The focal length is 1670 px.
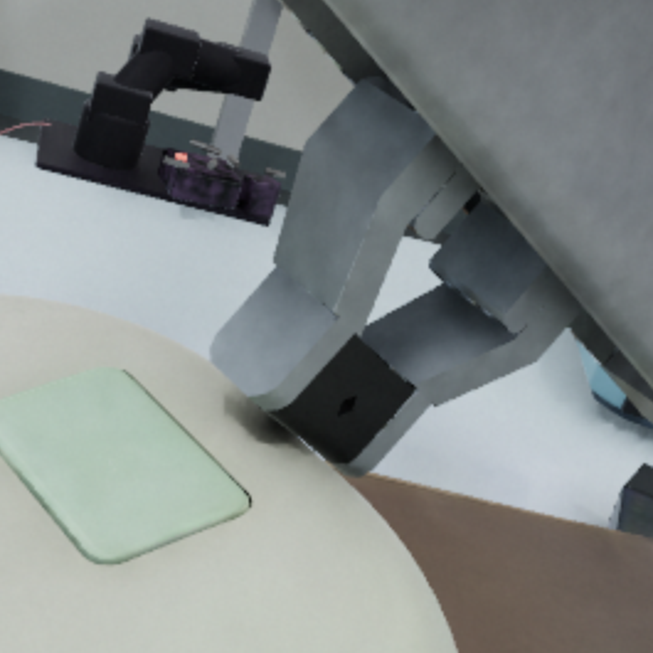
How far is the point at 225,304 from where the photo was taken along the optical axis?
125.5 centimetres

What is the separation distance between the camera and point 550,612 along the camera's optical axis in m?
0.774

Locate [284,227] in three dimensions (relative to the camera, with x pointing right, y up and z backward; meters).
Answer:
(-0.006, 0.015, -0.257)

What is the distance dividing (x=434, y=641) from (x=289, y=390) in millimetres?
44

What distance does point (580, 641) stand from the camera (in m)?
0.756

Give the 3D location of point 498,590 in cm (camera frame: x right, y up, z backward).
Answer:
(8.1, -12.3, -77.9)

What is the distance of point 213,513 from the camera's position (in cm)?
23.7

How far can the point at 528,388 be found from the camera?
1.286 meters

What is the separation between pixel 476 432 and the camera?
1.172 metres

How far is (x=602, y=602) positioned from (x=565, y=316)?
55.1 cm

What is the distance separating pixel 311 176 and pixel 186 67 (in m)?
1.241

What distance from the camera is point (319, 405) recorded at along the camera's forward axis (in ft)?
0.834

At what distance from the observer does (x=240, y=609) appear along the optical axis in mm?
222

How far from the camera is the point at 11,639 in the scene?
217 millimetres

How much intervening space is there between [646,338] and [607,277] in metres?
0.019

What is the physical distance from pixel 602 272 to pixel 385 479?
0.599 meters

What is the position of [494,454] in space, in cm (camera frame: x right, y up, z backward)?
(11.5, -8.8, -114.4)

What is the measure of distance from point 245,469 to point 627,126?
77mm
